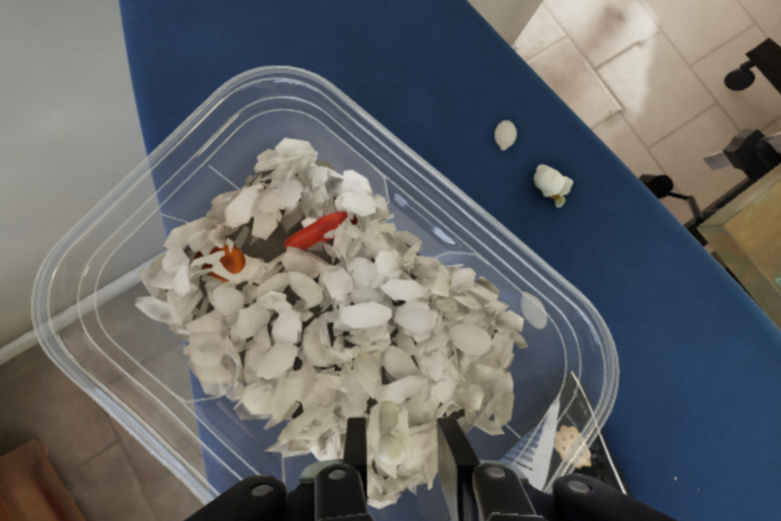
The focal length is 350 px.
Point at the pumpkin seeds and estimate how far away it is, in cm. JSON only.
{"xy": [438, 392], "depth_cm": 14.7}
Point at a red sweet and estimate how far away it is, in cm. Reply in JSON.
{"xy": [311, 231], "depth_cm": 15.5}
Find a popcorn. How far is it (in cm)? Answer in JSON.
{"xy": [551, 184], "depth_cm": 19.3}
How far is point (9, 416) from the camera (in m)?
1.01
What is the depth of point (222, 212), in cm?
15.6
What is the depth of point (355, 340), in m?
0.15
